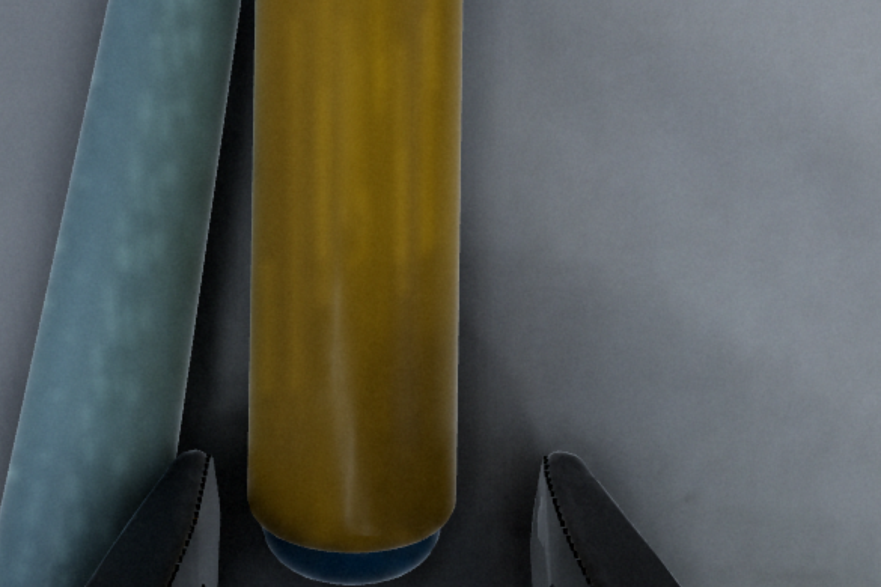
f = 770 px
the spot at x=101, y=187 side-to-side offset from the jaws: 0.03 m left.
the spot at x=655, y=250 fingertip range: 0.05 m.
